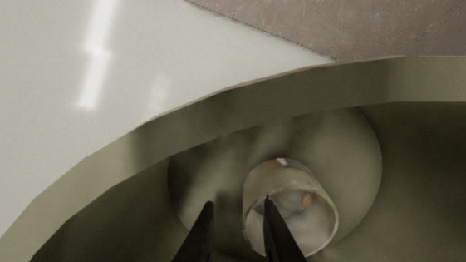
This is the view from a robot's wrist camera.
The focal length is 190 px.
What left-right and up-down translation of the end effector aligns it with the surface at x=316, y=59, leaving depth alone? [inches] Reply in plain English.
1.5 inches to the right and 2.7 inches up in the gripper frame.
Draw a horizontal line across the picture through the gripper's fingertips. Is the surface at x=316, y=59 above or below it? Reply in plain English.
In the picture, the surface at x=316, y=59 is above the gripper's fingertips.
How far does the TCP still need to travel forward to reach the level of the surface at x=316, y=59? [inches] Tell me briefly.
About 1.2 inches, forward only.
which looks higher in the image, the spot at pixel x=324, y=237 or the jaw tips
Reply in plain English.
In the image, the jaw tips appear higher than the spot at pixel x=324, y=237.
